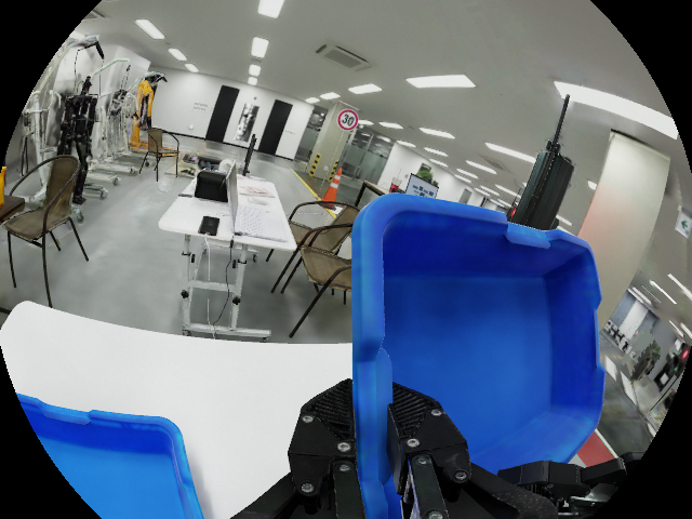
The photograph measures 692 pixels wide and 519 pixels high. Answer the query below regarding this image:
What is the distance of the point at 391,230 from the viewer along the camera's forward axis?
13.6 cm

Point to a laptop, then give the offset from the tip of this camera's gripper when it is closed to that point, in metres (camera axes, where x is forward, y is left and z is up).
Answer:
(242, 222), offset (0.871, 0.464, 0.246)

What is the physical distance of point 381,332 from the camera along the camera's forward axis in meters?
0.10

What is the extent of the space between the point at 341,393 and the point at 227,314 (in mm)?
1549

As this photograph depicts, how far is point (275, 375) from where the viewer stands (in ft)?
1.29

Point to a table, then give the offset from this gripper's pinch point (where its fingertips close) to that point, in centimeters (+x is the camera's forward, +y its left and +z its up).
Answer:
(185, 216), offset (72.8, 67.9, 26.1)

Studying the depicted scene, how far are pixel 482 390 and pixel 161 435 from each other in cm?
35.4

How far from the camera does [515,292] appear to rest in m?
0.23

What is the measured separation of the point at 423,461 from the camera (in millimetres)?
57

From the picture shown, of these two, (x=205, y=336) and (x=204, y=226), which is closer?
(x=204, y=226)

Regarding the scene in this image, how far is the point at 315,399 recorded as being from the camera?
0.11 meters

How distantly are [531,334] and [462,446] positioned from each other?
0.24m

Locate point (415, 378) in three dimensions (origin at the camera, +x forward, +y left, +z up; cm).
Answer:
(17.5, -5.6, -9.6)

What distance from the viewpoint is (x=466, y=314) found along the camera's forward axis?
205 mm

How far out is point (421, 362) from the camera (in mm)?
180

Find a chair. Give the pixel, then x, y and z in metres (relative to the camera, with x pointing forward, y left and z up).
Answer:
(335, 267), at (1.672, 0.070, -0.055)

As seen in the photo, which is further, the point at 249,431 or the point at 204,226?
the point at 204,226

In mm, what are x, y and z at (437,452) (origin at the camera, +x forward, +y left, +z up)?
(62, -31, -66)

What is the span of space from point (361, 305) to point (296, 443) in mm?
62

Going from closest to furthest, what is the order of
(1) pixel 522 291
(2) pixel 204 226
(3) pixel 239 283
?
(1) pixel 522 291, (2) pixel 204 226, (3) pixel 239 283
